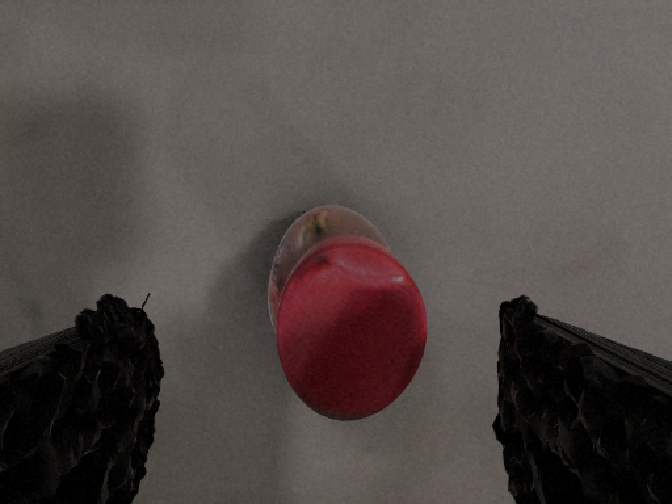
The spot at (x=379, y=183) is at a depth of 16.4 centimeters.
The distance from the camera to the spot at (x=563, y=38) is 15.7 centimeters.
The distance from the camera to the spot at (x=204, y=303) is 16.9 centimeters.
The camera's distance to the spot at (x=166, y=311) comes out to 17.0 centimeters.
Along the depth axis, the spot at (x=164, y=208) lies beyond the spot at (x=82, y=496) by 9.3 centimeters.
The camera's distance to the spot at (x=481, y=267) comes out to 16.8 centimeters.
